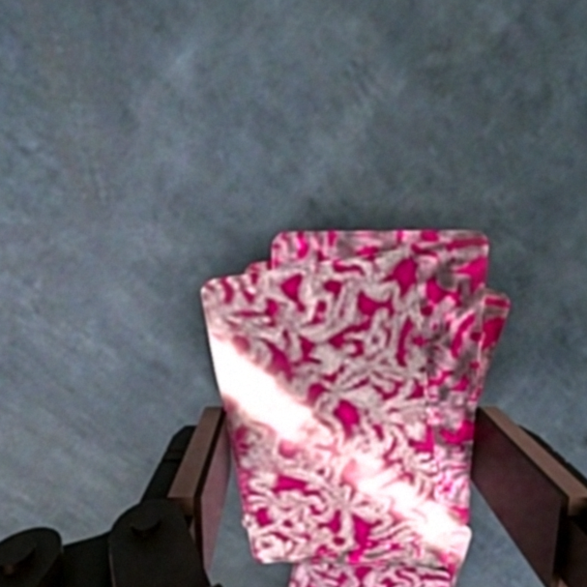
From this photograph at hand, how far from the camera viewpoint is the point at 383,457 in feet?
0.359

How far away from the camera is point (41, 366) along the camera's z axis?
127mm

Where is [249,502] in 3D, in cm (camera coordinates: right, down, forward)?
(-1.3, 6.0, 11.1)

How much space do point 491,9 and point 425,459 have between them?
13.5 centimetres

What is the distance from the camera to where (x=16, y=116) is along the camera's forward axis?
4.26 inches

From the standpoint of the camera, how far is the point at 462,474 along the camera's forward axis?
0.368 feet

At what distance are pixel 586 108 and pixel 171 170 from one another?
0.432 feet

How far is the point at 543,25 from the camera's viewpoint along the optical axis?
4.20 inches

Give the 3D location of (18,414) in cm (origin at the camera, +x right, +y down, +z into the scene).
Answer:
(-9.7, 4.1, 13.0)

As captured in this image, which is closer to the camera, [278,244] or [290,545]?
[278,244]

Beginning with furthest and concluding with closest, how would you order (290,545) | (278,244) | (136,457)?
(136,457) > (290,545) > (278,244)

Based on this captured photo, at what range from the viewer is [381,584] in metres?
0.143

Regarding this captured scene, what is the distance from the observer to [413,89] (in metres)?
0.110

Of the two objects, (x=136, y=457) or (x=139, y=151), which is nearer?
(x=139, y=151)

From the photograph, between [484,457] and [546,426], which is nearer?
[484,457]

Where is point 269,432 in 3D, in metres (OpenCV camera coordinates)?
(-0.007, 0.038, 0.106)

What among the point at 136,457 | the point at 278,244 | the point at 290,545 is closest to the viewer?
the point at 278,244

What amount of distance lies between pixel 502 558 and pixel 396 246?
0.133 metres

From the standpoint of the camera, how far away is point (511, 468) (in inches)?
3.61

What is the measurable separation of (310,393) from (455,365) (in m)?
0.041

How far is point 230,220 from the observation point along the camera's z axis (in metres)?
0.117

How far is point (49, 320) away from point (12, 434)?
0.149 feet
